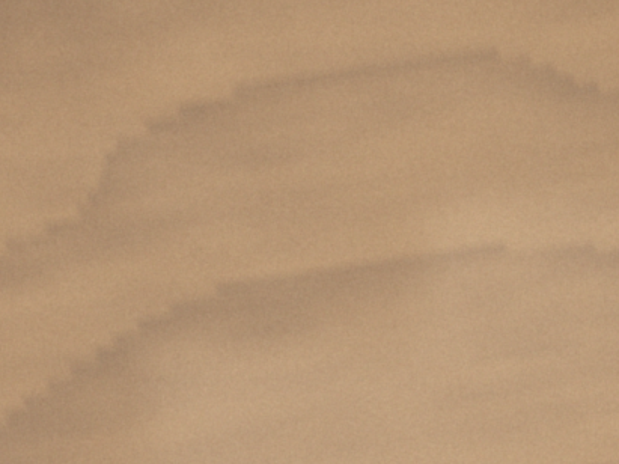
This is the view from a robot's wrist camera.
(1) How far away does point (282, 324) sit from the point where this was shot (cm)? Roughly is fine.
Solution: 5 centimeters
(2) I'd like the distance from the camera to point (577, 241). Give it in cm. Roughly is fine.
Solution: 5 centimeters
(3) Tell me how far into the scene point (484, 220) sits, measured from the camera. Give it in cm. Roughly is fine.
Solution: 5 centimeters
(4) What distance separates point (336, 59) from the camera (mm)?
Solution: 47 millimeters
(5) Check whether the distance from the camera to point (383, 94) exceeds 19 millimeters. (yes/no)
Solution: yes
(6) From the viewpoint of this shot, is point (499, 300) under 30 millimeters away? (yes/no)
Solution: no
